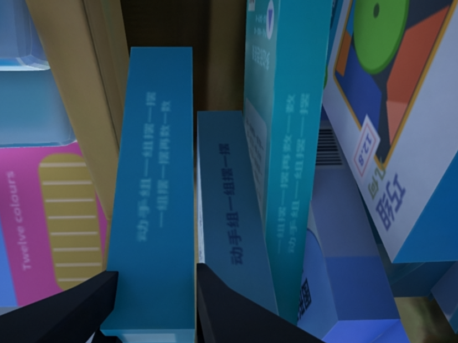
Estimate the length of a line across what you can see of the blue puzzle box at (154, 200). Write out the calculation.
Real span ~ 2.6 cm
Edge pixels: (114, 200), (193, 200)
Span in the image = 193 - 114 = 79 px
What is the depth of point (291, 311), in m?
0.194
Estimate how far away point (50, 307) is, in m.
0.083
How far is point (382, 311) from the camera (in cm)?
14.3
